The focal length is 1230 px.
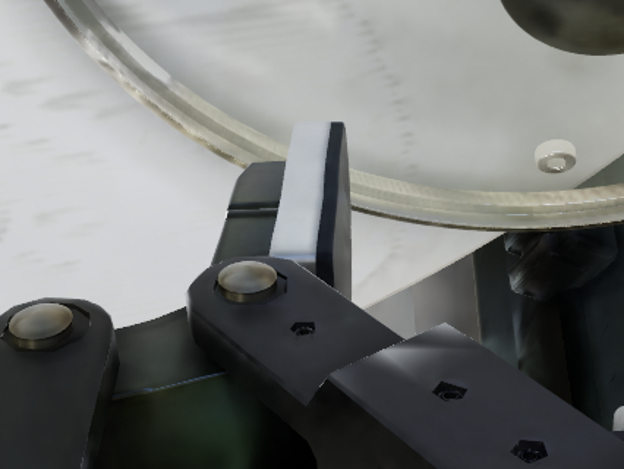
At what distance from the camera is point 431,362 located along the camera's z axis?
9.7 centimetres

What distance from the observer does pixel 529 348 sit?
70.6 cm

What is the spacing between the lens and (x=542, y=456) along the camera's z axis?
0.088 metres

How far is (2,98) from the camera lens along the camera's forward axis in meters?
0.318

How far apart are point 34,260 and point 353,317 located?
10.53 inches

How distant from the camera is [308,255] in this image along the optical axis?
0.413 ft

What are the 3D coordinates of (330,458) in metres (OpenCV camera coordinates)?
(0.002, 0.018, 0.101)

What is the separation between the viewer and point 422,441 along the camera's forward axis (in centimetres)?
8.9

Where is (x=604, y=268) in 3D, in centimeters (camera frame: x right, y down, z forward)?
(16.6, 2.0, 68.7)

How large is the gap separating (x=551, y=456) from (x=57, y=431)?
0.040 m

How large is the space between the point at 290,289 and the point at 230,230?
0.023m

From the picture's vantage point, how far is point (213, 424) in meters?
0.117

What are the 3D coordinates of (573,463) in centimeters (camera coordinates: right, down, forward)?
(1.8, 1.6, 8.5)

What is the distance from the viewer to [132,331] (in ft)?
0.400

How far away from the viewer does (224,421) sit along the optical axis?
0.117 meters
